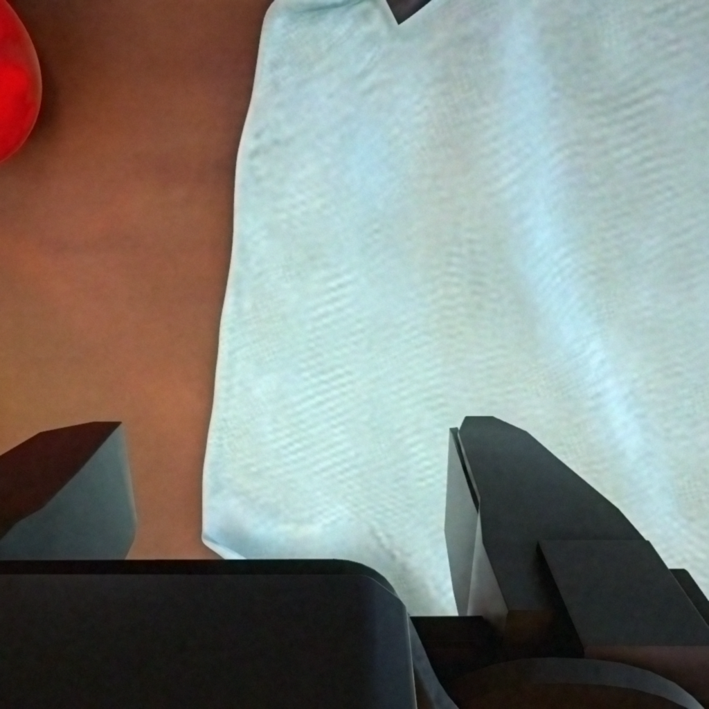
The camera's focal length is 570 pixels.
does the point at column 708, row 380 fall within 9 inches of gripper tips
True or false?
True
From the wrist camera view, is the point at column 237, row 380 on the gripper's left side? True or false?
True
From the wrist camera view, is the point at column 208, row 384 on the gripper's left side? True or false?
True
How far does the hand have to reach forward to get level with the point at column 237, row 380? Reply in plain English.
Depth-wise, along the approach, the point at column 237, row 380 lies in front of the fingers by 2.2 inches.
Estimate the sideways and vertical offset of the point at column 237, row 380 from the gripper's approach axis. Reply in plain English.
Aligning the claw with the point at column 237, row 380 in the gripper's own frame takes 0.8 inches left and 0.5 inches down.
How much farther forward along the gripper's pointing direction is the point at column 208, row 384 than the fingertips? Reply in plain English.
For the fingertips to be even with the point at column 208, row 384, the arm must advance 2.4 inches.
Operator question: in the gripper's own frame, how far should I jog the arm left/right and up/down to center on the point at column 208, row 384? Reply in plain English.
The sideways and vertical offset from the gripper's axis to the point at column 208, row 384 is 1.2 inches left and 0.7 inches down.
